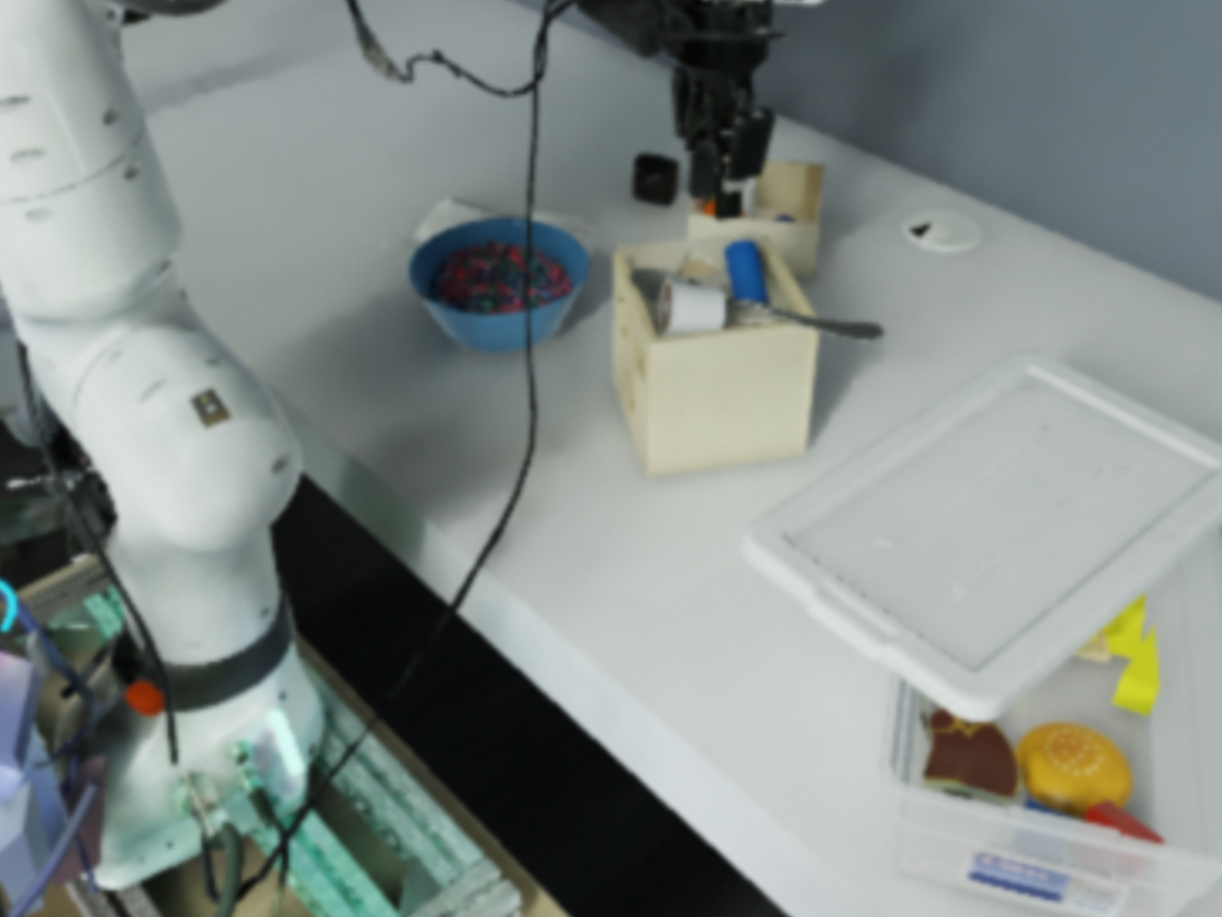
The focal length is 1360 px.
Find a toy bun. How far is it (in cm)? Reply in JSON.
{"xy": [1059, 754], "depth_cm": 89.4}
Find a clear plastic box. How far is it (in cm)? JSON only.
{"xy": [1042, 851], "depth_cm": 78.5}
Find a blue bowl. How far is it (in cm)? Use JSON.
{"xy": [428, 253], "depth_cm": 136.1}
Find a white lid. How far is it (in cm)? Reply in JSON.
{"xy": [955, 592], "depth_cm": 88.2}
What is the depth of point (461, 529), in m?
1.124
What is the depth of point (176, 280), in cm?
86.4
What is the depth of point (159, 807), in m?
0.974
